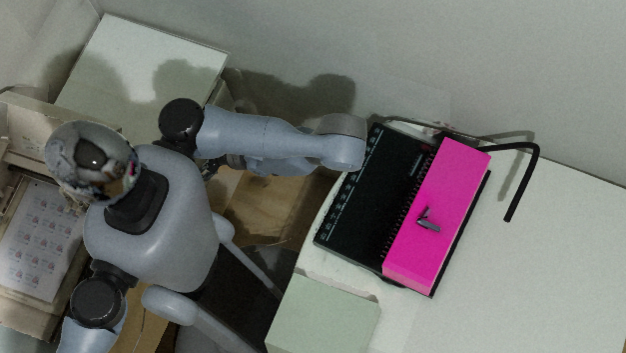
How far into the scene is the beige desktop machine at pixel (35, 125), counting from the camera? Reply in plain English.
In camera coordinates, the beige desktop machine at pixel (35, 125) has a depth of 233 cm.
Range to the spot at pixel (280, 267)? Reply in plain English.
The estimated depth of the spot at pixel (280, 267) from the camera is 282 cm.
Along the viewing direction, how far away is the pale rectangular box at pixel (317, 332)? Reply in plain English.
Along the camera's viewing axis, the pale rectangular box at pixel (317, 332) is 214 cm out.
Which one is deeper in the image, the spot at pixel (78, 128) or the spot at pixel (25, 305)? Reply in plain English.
Ranking the spot at pixel (25, 305) and the spot at pixel (78, 128) by depth, the farther comes out as the spot at pixel (25, 305).
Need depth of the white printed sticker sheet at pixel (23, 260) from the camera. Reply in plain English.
In camera coordinates, the white printed sticker sheet at pixel (23, 260) has a depth of 234 cm.
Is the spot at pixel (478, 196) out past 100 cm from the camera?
yes
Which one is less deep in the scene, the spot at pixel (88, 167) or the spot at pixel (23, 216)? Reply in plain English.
Between the spot at pixel (88, 167) and the spot at pixel (23, 216), the lens is nearest to the spot at pixel (88, 167).
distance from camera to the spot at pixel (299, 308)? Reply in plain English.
Looking through the camera, the spot at pixel (299, 308) is about 217 cm away.
